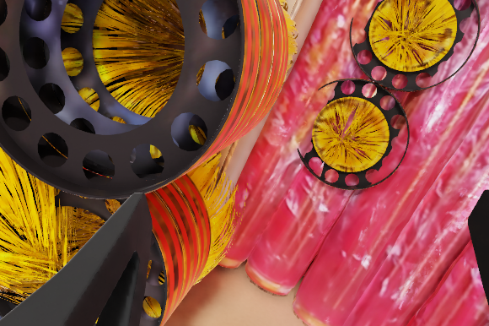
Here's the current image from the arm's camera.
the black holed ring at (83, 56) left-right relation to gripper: Left.
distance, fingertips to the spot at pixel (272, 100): 19.5 centimeters.
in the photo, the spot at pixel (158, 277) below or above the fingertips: Below.
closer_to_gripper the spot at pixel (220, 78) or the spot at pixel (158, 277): The spot at pixel (220, 78).
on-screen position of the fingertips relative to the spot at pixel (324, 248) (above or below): Above.
